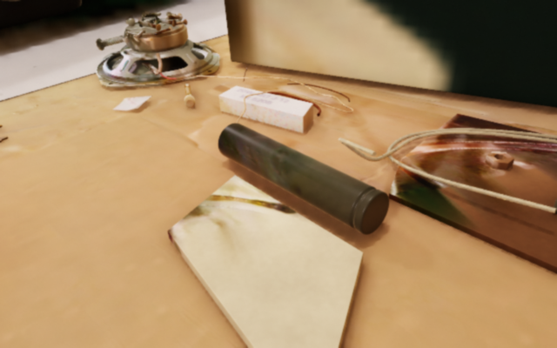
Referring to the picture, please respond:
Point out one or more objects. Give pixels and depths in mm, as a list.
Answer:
- cream wire (409,169): 261 mm
- silver speaker (146,55): 420 mm
- cream angular plate (228,239): 218 mm
- white paper scrap (131,103): 375 mm

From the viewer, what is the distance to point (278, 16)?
396mm

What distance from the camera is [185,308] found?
0.192 m

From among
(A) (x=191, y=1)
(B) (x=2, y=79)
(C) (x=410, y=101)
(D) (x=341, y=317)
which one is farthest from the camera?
(A) (x=191, y=1)

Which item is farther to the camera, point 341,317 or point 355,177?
point 355,177

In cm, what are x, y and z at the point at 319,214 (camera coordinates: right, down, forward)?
(2.2, 2.2, 24.2)

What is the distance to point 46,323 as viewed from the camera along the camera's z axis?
0.618 ft

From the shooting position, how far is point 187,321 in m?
0.186

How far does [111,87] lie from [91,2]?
0.418m

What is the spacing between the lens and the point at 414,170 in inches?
10.15

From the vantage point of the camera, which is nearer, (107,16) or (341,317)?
(341,317)

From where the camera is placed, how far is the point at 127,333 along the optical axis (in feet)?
0.598

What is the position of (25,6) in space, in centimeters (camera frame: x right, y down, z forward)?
(-34.5, -22.9, 62.1)

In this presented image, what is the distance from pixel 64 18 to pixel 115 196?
0.495 metres

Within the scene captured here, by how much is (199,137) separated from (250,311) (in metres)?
0.169

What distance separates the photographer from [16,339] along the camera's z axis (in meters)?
0.182

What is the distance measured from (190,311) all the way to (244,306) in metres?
0.025

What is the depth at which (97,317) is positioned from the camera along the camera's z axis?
19.0 cm
